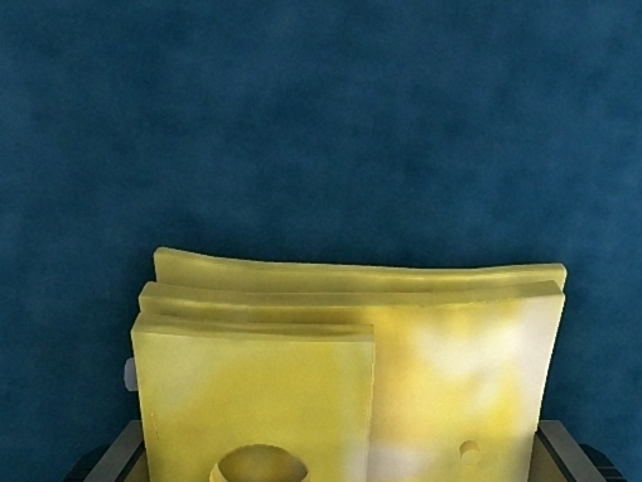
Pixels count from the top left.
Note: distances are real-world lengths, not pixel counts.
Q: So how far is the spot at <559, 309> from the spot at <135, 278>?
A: The estimated distance from the spot at <135, 278> to the spot at <559, 309> is 82 millimeters.
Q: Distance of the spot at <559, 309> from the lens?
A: The spot at <559, 309> lies at roughly 123 millimeters from the camera.
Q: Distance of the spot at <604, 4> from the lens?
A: From the viewpoint of this photo, the spot at <604, 4> is 119 millimeters away.
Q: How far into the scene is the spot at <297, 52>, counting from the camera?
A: Measured from the camera, the spot at <297, 52> is 124 millimeters away.
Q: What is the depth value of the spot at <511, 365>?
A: From the lens, the spot at <511, 365> is about 127 millimeters away.
